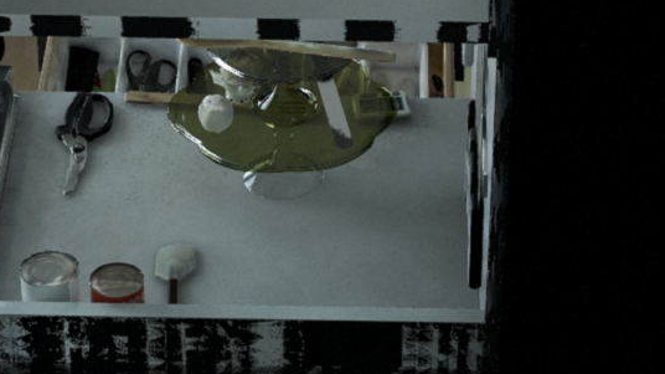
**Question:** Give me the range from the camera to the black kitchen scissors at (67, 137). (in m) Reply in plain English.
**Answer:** It's 4.2 meters away.

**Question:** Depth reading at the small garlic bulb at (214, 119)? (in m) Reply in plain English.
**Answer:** About 4.0 meters from the camera.

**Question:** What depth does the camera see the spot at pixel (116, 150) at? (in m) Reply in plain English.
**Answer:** I'd say 4.2 meters.

